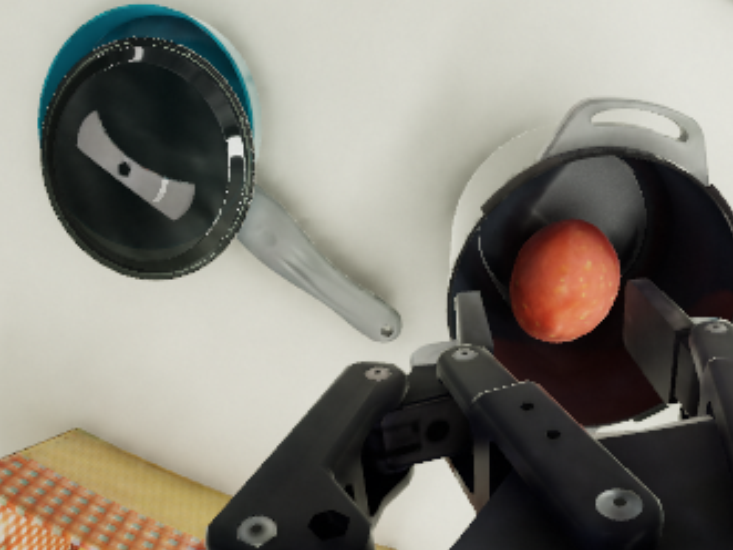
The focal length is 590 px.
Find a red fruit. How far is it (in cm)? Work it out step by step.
Location: (563, 291)
Opposite edges: (564, 220), (564, 340)
Size in the image = 340 - 220 = 120 px
Real size ≈ 5.3 cm
Depth = focal length * real size / size in the image = 590 * 5.3 / 120 = 26.1 cm
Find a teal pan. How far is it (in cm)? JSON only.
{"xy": [313, 278], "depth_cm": 26.4}
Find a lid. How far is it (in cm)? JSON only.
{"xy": [125, 202], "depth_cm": 24.3}
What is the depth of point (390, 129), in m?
0.275
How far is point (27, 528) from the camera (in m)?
0.271
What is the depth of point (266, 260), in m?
0.265
